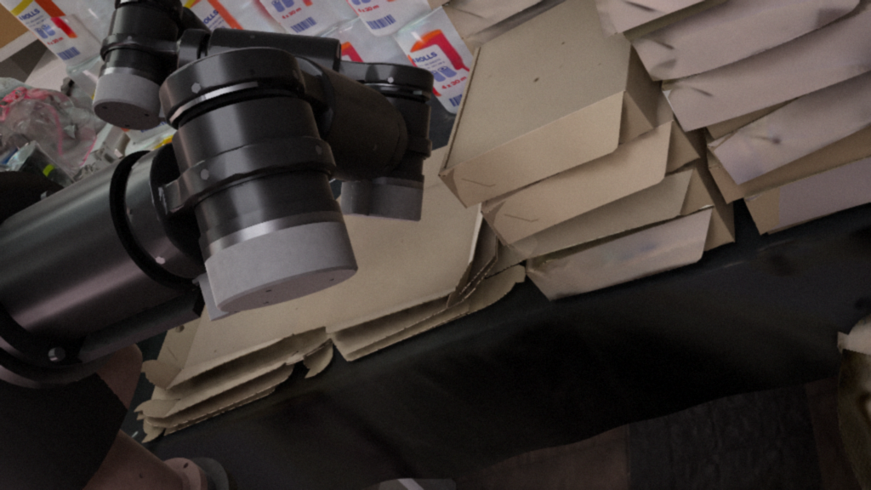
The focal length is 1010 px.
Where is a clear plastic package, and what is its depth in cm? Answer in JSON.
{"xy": [63, 152], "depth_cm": 188.0}
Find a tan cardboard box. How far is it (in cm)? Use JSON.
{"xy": [511, 111], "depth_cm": 110.9}
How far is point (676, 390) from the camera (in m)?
1.277
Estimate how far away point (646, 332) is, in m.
1.217
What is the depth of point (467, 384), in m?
1.326
